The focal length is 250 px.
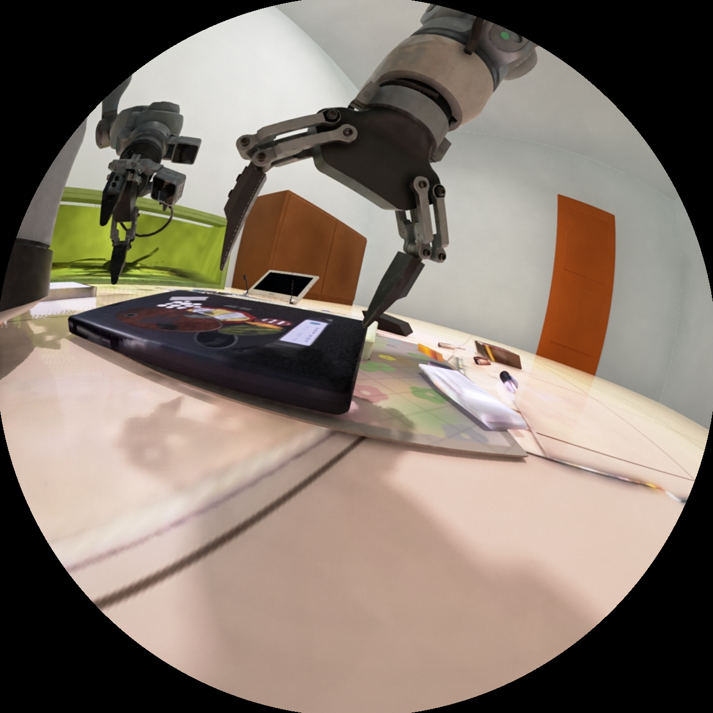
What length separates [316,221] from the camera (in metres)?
1.683

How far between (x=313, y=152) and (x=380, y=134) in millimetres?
40

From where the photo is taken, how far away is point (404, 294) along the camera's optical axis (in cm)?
16.2

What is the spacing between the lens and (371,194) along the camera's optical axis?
4.95 inches

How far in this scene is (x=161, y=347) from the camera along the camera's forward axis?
12.4 centimetres

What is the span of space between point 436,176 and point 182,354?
0.192 meters

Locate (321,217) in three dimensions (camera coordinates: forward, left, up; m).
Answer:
(1.713, 0.275, 1.080)

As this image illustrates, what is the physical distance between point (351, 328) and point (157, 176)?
31.2 centimetres

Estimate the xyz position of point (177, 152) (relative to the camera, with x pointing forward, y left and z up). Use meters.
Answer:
(0.213, 0.269, 0.306)

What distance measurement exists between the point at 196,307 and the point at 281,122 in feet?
0.681

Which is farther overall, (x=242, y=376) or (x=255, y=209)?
(x=255, y=209)

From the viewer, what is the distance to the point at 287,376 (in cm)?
12.5

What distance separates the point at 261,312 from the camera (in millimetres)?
244

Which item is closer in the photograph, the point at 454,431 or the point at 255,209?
the point at 454,431

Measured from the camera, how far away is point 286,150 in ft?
0.289

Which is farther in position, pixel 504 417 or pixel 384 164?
pixel 504 417

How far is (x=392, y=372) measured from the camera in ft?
0.841

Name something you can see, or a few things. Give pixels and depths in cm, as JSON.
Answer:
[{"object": "black flat rectangular box", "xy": [202, 345], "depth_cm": 13.9}]
